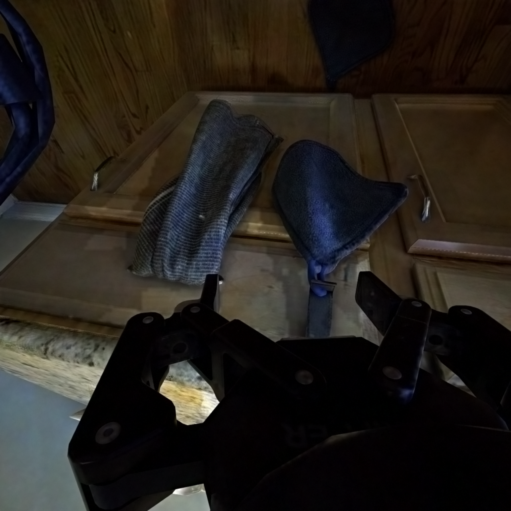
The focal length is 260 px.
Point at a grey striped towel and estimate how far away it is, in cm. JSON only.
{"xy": [221, 138], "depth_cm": 41.6}
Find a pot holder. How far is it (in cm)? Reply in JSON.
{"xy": [342, 49], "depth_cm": 73.3}
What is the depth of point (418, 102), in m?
0.65
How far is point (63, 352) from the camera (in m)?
0.25
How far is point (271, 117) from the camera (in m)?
0.64
